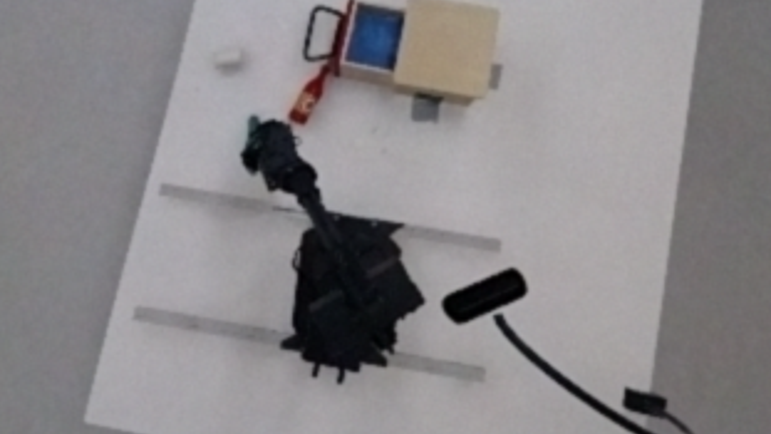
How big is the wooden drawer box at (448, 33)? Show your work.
Real size ≈ 16.0 cm
Opposite edges: (438, 96), (454, 0)
Size in pixels = √((454 − 438)² + (96 − 0)²) = 97 px
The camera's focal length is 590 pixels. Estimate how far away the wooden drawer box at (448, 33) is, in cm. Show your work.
Distance from the camera = focal length × real size ÷ size in pixels = 590 × 16.0 ÷ 97 = 97.3 cm
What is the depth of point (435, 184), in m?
1.005
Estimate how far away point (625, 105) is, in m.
1.017
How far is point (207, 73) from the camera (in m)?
1.046
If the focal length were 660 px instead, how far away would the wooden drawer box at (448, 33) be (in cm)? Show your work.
Distance from the camera = focal length × real size ÷ size in pixels = 660 × 16.0 ÷ 97 = 108.9 cm
